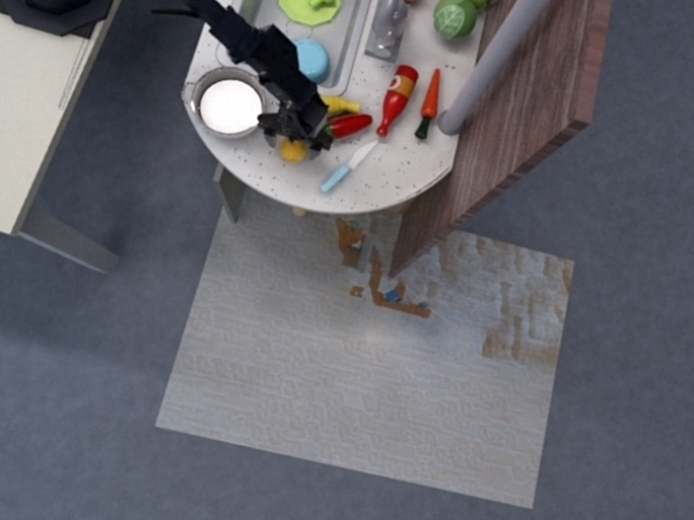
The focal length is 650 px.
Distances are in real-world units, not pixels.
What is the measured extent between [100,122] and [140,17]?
258 mm

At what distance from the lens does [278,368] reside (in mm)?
1381

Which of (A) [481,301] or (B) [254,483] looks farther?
(A) [481,301]

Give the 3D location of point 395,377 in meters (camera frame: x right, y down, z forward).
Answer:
(0.105, 0.251, 1.398)

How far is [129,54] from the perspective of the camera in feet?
4.77

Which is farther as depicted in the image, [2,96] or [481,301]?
[481,301]

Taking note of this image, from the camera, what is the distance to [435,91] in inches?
36.99

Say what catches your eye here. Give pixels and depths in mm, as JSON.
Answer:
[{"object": "red sauce bottle", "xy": [409, 78], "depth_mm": 920}, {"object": "silver pan", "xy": [213, 105], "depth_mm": 924}, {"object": "green cabbage", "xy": [446, 15], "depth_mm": 915}]

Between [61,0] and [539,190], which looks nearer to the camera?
[61,0]

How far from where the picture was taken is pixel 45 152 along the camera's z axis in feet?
2.90

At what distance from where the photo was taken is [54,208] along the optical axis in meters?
1.39

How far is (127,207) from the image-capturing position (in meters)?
1.41

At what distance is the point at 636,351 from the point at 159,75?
124.2 centimetres

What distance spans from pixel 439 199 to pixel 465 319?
0.50 m

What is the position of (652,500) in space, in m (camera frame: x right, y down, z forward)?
(0.676, 0.531, 1.405)

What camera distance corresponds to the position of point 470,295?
1.44m

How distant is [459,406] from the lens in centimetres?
139.9

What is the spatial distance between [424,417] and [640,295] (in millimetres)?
585
